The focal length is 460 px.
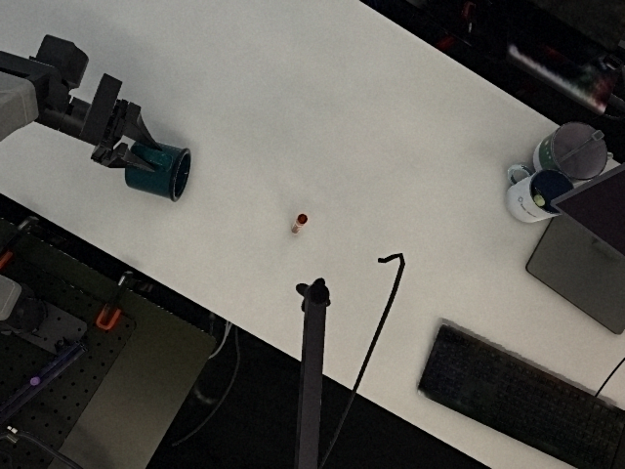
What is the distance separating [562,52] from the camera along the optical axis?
1201mm

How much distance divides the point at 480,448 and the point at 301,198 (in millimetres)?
628

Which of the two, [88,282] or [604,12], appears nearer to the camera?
[88,282]

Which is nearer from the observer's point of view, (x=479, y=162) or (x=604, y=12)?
(x=479, y=162)

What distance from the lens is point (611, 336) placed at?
3.366 feet

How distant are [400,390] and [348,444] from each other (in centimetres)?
91.1

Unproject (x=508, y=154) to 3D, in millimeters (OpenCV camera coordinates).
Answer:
(447, -182, 1051)

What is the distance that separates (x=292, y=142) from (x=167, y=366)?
0.51 meters

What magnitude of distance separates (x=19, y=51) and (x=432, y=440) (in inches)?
69.63

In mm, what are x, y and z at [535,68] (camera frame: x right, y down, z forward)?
(578, -429, 1192)

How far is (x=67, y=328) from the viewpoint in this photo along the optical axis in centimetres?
81.1

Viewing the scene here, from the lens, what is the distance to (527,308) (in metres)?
1.00

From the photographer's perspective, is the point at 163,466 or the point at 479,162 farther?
the point at 163,466

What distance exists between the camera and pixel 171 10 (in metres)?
0.97

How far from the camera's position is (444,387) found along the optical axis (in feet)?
3.04

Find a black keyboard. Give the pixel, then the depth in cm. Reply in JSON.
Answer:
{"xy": [585, 419], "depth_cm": 96.2}

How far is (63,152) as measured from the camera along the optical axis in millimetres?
887

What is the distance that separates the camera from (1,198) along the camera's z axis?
5.366ft
